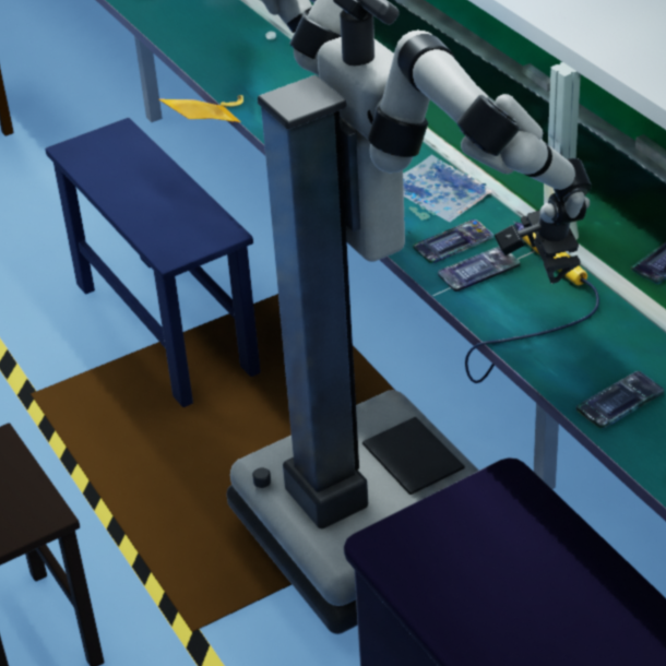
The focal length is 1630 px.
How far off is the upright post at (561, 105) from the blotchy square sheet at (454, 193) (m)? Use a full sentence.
The segment joining the blotchy square sheet at (454, 193) and the upright post at (561, 105) has a length of 0.43 metres.
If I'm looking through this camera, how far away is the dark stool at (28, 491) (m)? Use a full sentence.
The depth of the dark stool at (28, 491) is 3.32 metres.
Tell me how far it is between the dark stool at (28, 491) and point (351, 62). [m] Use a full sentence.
The dark stool at (28, 491) and point (351, 62) sit about 1.10 metres from each other.
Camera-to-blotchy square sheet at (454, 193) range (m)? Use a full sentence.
By my estimate, the blotchy square sheet at (454, 193) is 3.53 metres from the camera.
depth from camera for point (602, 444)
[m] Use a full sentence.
From the lens, point (602, 444) is about 2.93 metres away.
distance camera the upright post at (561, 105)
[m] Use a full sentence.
From the viewpoint of this photo, the upright post at (561, 105) is 3.17 metres away.
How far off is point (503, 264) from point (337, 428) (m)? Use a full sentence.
In the real scene, point (337, 428) and point (503, 264) are separated by 0.49 metres, point to point.
